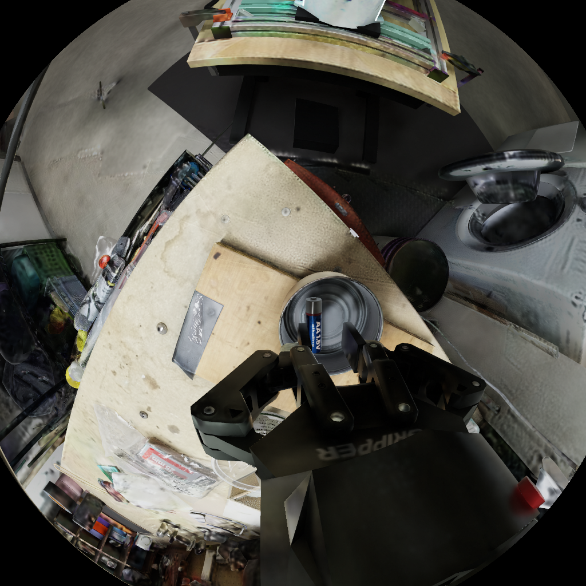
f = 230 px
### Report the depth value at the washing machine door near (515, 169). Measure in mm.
379

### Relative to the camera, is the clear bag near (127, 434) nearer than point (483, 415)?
yep

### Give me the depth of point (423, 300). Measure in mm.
767

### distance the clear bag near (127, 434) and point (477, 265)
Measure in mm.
988

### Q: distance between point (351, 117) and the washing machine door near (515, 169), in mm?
866

